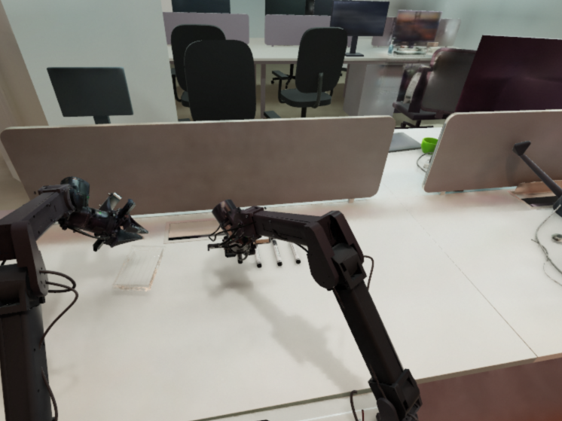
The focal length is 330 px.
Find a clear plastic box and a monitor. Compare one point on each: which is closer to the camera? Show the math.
Clear plastic box: at (142, 257), depth ≈ 100.6 cm
Monitor: at (108, 85), depth ≈ 140.2 cm
Compare the depths: 100.6 < 140.2
Answer: clear plastic box
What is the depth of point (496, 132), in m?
1.225
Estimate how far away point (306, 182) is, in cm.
119.8
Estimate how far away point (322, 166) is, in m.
1.168
